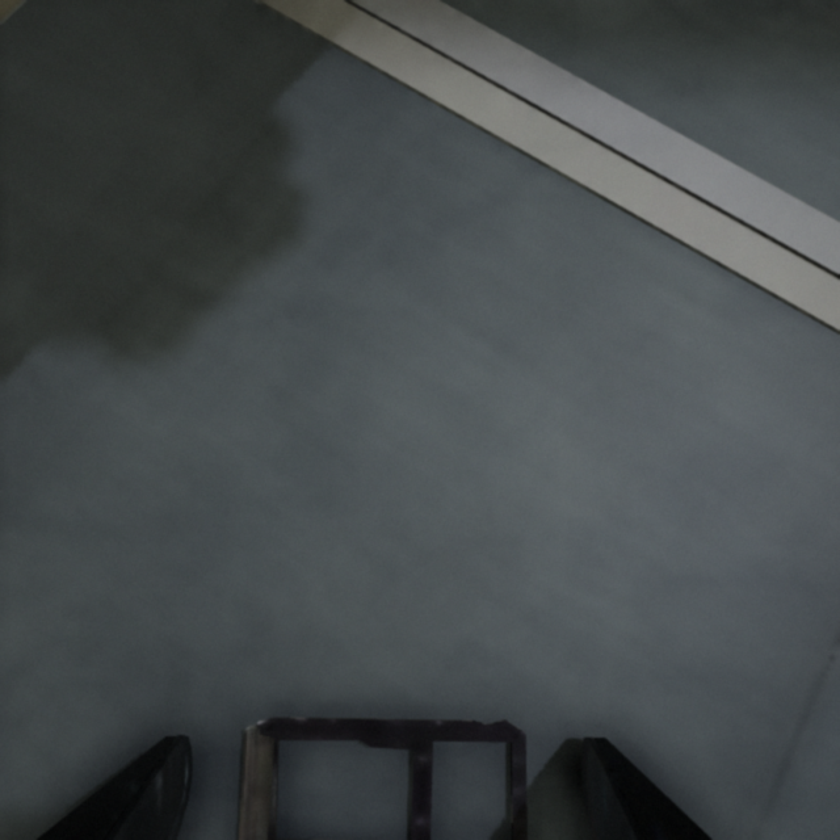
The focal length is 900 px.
You point straight at the point at (319, 570) after moving 8 mm to the left and 18 mm up.
In the tool frame, the point at (751, 591) is offset from the fingertips by 42 mm to the right, 16 mm up and 8 mm forward.
In the plane at right angles to the fingers, the tool must move to align with the point at (692, 36) by 40 mm to the right and 82 mm up.
In the pointing direction, the distance still to close between the jaws and the point at (319, 570) is 10 mm.
